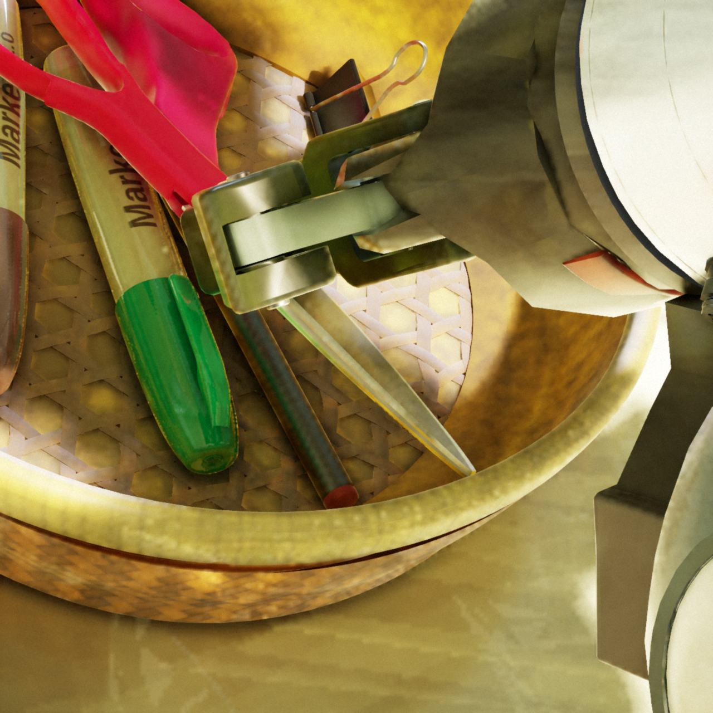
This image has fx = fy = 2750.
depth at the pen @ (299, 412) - 67.8 cm
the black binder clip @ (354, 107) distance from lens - 74.6 cm
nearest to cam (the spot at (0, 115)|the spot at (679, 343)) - The spot at (679, 343)
